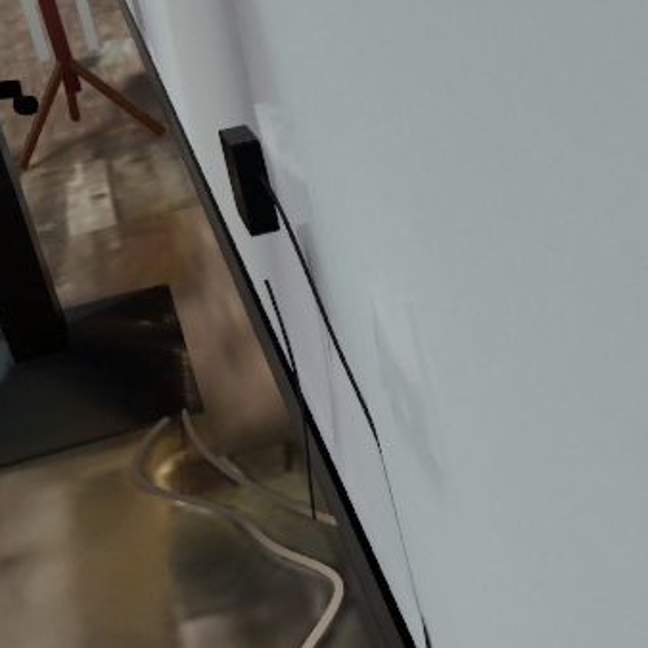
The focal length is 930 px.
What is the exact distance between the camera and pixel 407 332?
1.641ft

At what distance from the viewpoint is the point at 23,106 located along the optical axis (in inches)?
102.89

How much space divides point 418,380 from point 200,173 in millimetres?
1291

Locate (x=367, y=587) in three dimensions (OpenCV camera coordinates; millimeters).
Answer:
(41, 250, 869)

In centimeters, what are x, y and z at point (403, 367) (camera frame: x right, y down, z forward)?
(4.5, 2.5, 52.8)

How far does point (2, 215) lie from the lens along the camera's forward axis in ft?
3.914

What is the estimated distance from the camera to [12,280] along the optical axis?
123.7 centimetres

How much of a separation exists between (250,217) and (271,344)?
50.3 cm

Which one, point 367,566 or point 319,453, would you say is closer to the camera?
point 367,566

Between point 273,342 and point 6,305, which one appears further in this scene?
point 6,305

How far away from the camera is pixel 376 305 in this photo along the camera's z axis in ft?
1.830

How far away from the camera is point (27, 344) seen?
4.220 ft

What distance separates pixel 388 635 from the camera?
0.811 m

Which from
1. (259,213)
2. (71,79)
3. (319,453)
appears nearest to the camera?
(259,213)

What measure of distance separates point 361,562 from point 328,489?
4.85 inches

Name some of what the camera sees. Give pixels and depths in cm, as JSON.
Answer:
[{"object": "black power adapter", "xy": [240, 173], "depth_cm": 69.4}, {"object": "red coat stand", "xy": [69, 69], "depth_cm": 223.1}]

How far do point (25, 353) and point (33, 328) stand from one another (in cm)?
4.1

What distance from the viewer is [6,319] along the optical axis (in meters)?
1.261
